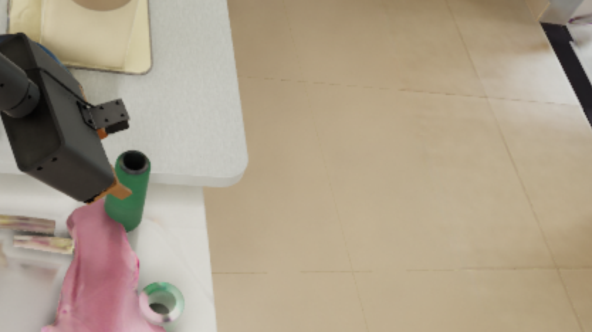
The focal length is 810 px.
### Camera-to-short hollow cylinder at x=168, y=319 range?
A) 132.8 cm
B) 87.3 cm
B) 87.3 cm

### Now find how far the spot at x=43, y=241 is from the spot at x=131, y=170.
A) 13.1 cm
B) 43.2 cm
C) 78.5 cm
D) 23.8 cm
A) 13.1 cm

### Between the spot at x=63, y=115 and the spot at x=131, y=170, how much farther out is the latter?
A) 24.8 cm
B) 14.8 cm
B) 14.8 cm

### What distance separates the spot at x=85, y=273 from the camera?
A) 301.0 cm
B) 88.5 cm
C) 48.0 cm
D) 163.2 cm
B) 88.5 cm

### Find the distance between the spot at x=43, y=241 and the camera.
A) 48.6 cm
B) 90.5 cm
B) 90.5 cm

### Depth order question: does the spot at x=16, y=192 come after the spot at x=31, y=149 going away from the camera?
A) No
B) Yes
B) Yes

